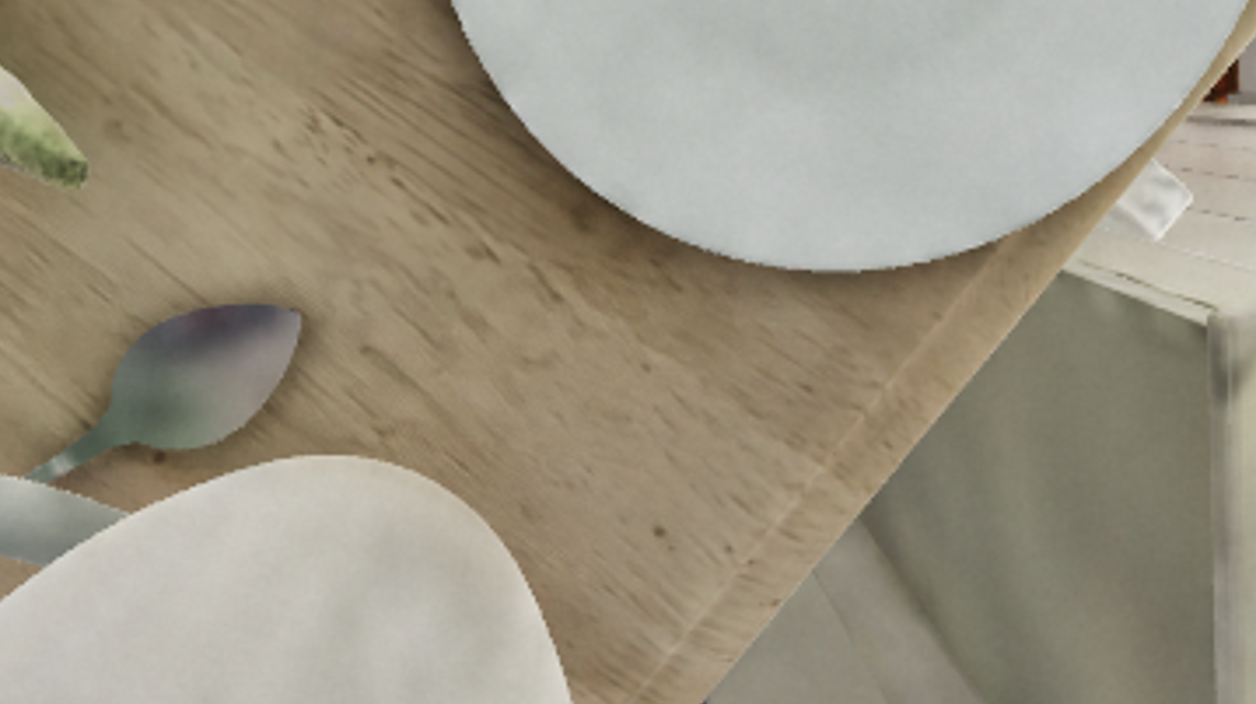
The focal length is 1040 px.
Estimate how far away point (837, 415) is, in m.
0.246
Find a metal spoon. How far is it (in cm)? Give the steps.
Location: (197, 394)
Opposite edges: (122, 359), (208, 444)
Size in the image = sqrt((208 - 122)^2 + (444 - 359)^2) = 121 px
Actual size ≈ 2.7 cm
Distance from the camera = focal length * actual size / size in the image = 1040 * 2.7 / 121 = 23.2 cm
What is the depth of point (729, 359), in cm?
24.3
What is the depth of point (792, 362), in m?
0.243
